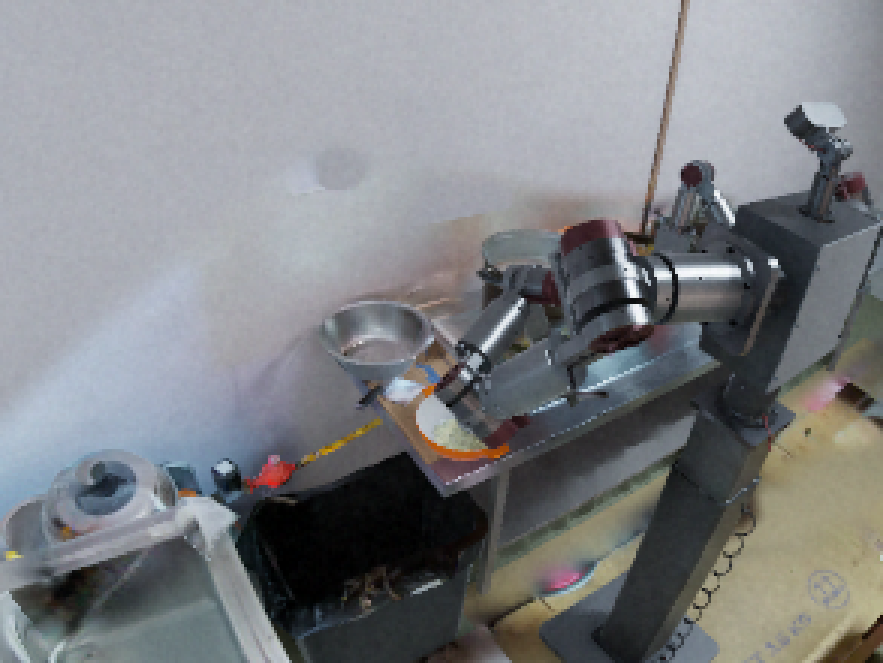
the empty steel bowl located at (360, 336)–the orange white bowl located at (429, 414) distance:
0.4 m.
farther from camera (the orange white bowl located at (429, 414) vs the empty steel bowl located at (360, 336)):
The empty steel bowl.
